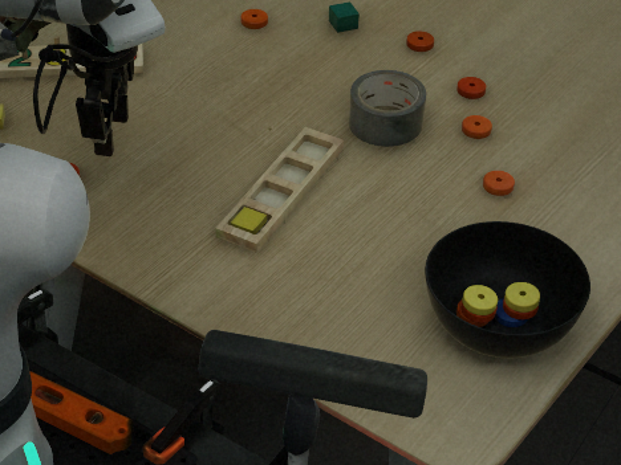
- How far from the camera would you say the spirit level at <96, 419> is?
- approximately 1.39 meters
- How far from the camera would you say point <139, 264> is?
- approximately 1.52 meters
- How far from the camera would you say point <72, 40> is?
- approximately 1.47 meters
